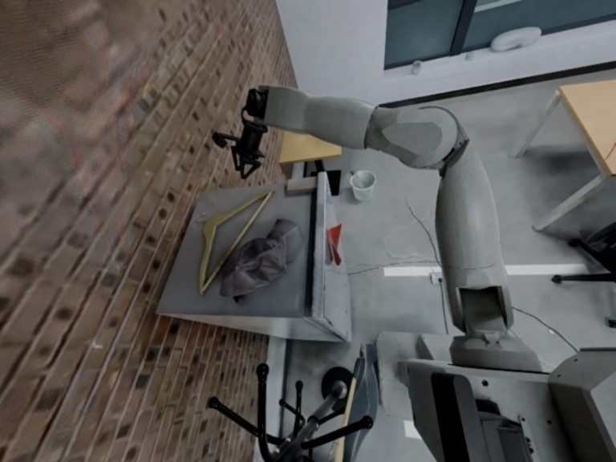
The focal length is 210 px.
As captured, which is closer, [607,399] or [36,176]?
[607,399]

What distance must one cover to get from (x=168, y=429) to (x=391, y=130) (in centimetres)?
121.3

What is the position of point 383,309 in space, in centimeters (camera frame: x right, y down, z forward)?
(67.0, 69.1, 188.7)

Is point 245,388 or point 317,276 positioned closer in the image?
point 317,276

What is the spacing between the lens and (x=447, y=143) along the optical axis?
0.402 m

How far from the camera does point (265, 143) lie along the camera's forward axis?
5.895ft

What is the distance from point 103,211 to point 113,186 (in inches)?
3.31

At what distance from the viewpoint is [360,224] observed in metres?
2.343

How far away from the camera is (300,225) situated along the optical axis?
720 mm

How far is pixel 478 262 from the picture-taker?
17.40 inches

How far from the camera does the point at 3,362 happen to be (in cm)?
43.9

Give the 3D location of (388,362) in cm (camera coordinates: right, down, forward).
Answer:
(56.6, 92.6, 149.9)

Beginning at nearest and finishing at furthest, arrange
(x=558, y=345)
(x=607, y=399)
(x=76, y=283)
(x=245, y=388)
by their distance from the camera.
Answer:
(x=607, y=399) < (x=76, y=283) < (x=245, y=388) < (x=558, y=345)

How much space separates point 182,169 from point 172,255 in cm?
36.8

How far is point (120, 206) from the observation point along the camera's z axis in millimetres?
672

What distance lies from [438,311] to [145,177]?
2.136 metres

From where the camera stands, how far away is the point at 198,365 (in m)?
0.950
